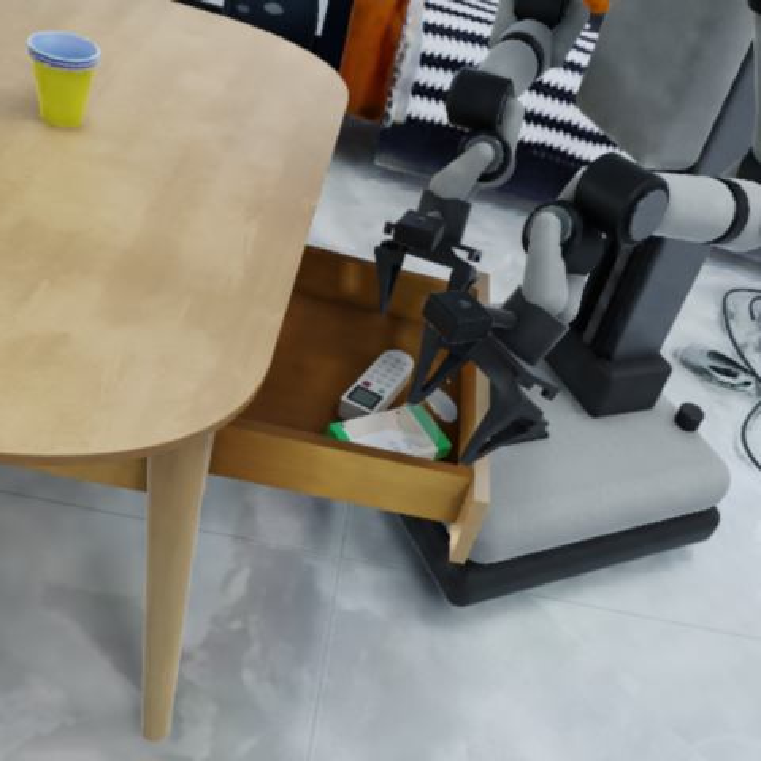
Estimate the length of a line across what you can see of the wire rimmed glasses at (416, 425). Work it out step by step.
Physical size ~ 5.3 cm
Edge pixels: (401, 407), (432, 443)
Size in pixels = sqrt((432 - 401)**2 + (443 - 407)**2) = 48 px
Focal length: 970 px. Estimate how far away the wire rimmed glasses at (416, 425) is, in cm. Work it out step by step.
Depth = focal length * physical size / size in pixels = 970 * 5.3 / 48 = 107.1 cm
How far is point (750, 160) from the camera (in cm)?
100.3
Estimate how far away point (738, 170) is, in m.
1.013
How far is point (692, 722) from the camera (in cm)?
131.1
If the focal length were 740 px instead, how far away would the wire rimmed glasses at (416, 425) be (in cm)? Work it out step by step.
Depth = focal length * physical size / size in pixels = 740 * 5.3 / 48 = 81.7 cm
